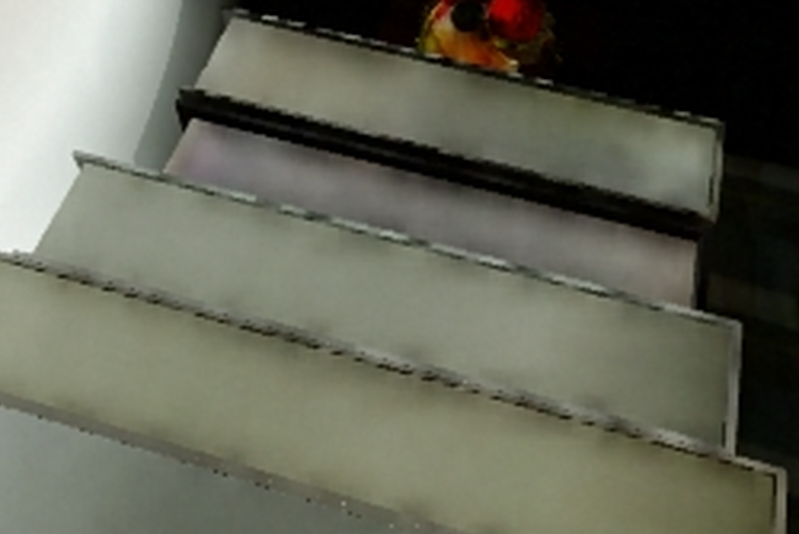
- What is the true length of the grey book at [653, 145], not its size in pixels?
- ~0.153 m
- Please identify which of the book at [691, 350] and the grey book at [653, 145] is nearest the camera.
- the book
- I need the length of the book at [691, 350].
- ~0.159 m
